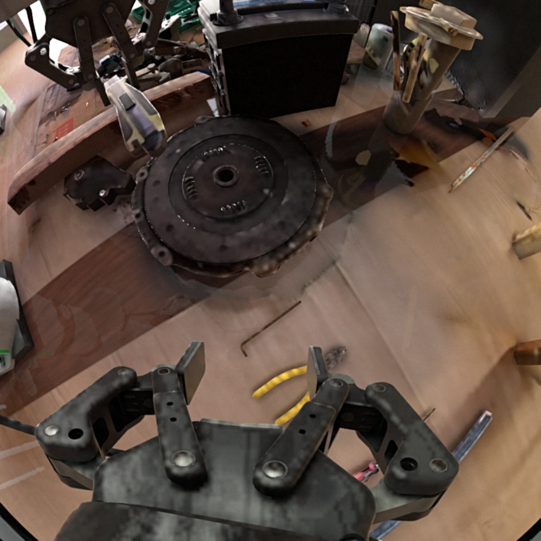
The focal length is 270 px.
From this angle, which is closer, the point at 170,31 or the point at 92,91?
the point at 170,31

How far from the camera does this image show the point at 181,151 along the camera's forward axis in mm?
327

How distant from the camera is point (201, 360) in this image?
14.8cm

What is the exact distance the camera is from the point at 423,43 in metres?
0.20

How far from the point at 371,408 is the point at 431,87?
1.385 feet

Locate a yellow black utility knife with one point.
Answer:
(128,107)

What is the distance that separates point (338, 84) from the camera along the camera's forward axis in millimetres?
357

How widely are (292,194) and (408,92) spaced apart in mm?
219

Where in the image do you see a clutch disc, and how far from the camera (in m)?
(245, 168), 0.318 m

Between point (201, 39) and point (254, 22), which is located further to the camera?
point (201, 39)

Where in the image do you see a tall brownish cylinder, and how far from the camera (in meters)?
(415, 94), 0.308 meters

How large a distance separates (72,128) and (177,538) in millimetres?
625

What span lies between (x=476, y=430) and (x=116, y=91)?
61.3 centimetres

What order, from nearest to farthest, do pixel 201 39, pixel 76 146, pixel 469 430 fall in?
pixel 469 430 < pixel 76 146 < pixel 201 39

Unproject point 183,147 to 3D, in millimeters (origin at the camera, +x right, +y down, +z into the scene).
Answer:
(-119, -168, 329)

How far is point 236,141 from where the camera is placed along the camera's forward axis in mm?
335

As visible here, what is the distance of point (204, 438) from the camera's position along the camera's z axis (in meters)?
0.08

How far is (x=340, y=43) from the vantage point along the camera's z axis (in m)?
0.27

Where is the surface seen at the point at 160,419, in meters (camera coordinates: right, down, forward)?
(-0.036, 0.049, 0.074)

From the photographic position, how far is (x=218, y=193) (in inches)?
12.16

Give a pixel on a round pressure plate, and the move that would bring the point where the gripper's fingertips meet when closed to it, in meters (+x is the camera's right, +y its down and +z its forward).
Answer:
(273,262), offset (0.013, -0.061, 0.131)
